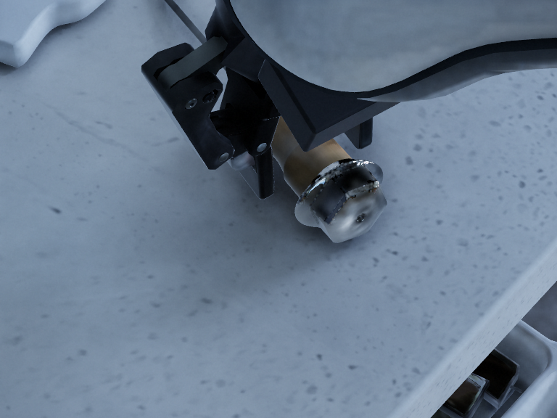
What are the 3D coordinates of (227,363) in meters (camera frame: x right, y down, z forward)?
(-0.022, 0.066, 0.926)

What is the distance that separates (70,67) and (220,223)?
0.114 m

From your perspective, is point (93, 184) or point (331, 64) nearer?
point (331, 64)

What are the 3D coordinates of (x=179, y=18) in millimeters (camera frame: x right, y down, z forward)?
(-47, -91, 1033)

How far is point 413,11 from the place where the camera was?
2.061ft

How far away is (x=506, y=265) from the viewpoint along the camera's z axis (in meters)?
0.951

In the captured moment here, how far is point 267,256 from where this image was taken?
3.137 feet

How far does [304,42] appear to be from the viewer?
65.5cm

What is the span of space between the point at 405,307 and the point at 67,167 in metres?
0.170

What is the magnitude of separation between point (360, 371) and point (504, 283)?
0.077 m

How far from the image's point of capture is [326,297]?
944 millimetres

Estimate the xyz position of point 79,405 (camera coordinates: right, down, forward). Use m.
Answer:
(-0.085, 0.083, 0.917)

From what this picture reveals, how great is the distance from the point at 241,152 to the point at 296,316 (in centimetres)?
7.6

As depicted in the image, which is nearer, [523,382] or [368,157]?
[368,157]

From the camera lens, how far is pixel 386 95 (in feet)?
2.185

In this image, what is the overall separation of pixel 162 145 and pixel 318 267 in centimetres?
9.8

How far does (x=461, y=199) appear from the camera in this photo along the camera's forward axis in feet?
3.185

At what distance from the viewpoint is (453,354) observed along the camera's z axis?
0.927 metres

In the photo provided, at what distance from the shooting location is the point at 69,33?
1.029 m

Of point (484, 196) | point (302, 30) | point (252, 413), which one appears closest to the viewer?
point (302, 30)

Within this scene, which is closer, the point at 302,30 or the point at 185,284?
the point at 302,30

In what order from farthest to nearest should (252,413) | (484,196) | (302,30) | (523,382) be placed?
(523,382)
(484,196)
(252,413)
(302,30)

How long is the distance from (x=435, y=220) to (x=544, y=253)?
0.166 ft
